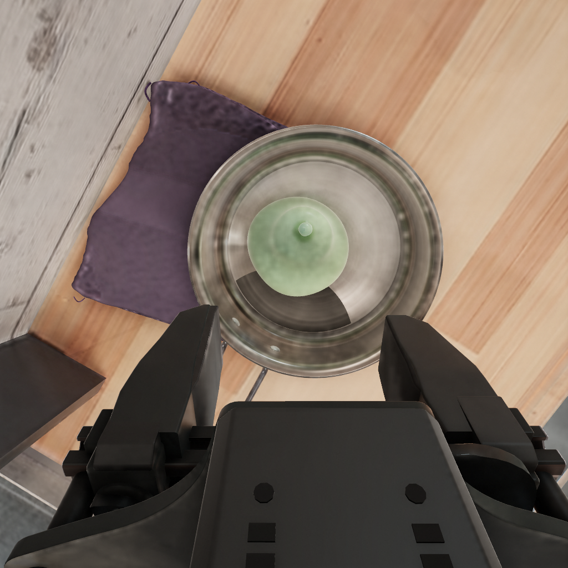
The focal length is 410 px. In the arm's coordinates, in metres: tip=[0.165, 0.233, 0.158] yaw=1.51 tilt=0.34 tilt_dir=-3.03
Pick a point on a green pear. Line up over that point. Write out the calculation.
Green pear: pixel (279, 251)
Where the gripper would land: (302, 302)
Offset right in the picture ≈ -0.008 m
Offset up in the picture ≈ 0.028 m
Picture right, in the arm's axes = (cos(yaw), sin(yaw)) = (cos(1.51), sin(1.51)) = (0.061, 0.998)
Picture up, in the arm's axes = (-sin(yaw), cos(yaw)) = (-0.998, 0.061)
Move = offset right × picture right + offset up × picture up = -0.008 × (0.061, 0.998) + 0.028 × (-0.998, 0.061) = (-0.028, -0.006) m
Goal = tip + move = (0.165, 0.233) + (-0.028, -0.006) = (0.137, 0.227) m
Length of the move = √((-0.028)² + (-0.006)²) = 0.029 m
Lined up before the move (within 0.02 m)? 0.029 ≥ 0.02, so no
